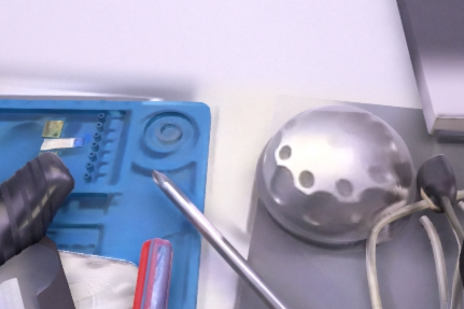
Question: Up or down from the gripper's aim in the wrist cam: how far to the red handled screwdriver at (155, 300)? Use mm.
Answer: down: 134

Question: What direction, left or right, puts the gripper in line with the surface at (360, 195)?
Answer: right

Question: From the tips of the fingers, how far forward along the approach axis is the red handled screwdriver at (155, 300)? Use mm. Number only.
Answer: 106

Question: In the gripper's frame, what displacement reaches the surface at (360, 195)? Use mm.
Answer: right: 62, down: 107, forward: 146

